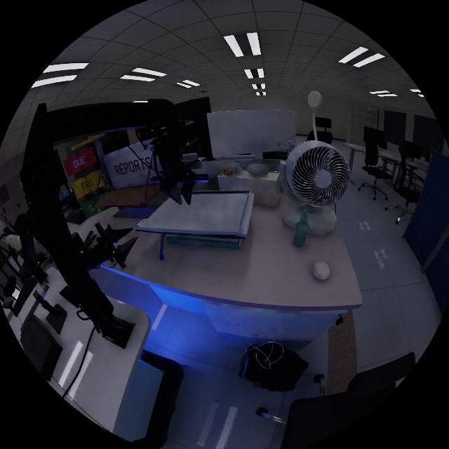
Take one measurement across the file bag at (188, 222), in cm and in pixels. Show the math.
True size ≈ 29.2 cm
Edge pixels: (151, 232), (252, 206)
Size in the image = √((252 − 151)² + (232 − 206)²) = 104 px
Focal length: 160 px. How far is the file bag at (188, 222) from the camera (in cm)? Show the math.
Distance = focal length × true size ÷ size in the image = 160 × 29.2 ÷ 104 = 44.9 cm
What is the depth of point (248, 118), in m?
0.70
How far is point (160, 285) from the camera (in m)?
0.40
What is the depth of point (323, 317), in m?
0.35
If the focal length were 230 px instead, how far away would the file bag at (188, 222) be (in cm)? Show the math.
Distance = focal length × true size ÷ size in the image = 230 × 29.2 ÷ 104 = 64.6 cm
